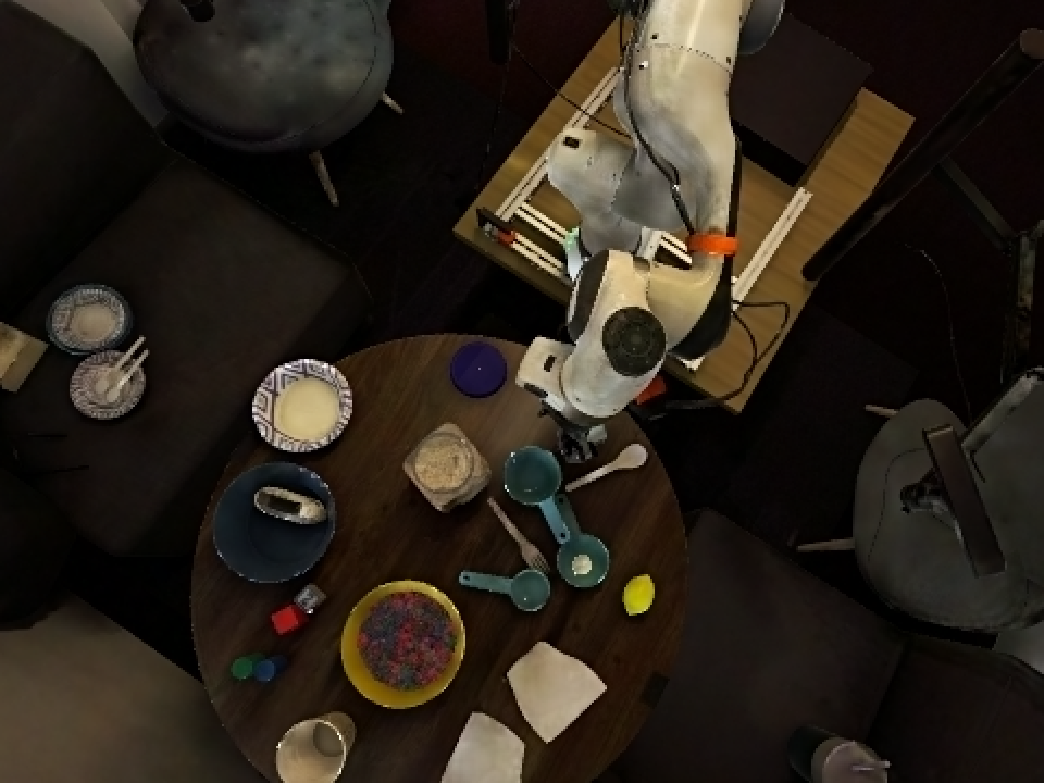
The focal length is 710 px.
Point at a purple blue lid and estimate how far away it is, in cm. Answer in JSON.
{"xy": [466, 366], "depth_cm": 118.2}
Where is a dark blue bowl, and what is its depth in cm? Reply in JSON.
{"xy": [290, 544], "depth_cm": 110.5}
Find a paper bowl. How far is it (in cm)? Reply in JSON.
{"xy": [85, 403], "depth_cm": 172.1}
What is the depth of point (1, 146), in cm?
156.9
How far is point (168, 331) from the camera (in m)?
1.80
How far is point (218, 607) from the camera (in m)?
1.08
